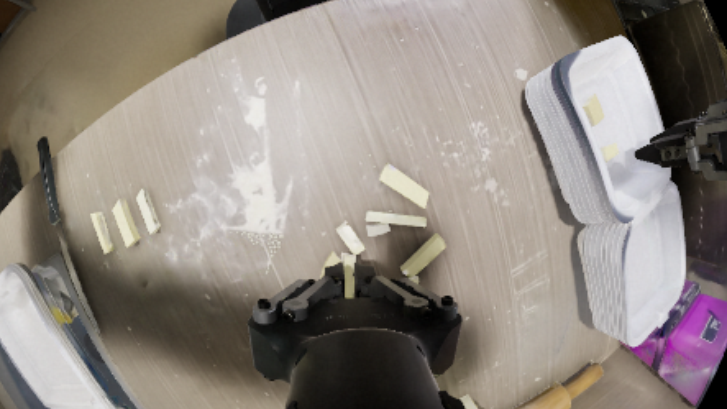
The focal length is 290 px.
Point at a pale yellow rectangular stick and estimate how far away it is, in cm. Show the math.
Pixel: (435, 240)
Opposite edges: (404, 274), (442, 238)
Size in the image = √((442 − 404)² + (274 − 238)²) = 52 px
Physical size ≈ 4.8 cm
Distance from the camera = focal length × physical size / size in the image = 290 × 4.8 / 52 = 26.8 cm
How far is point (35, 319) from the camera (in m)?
0.254
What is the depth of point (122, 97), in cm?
114.5
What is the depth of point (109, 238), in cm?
26.1
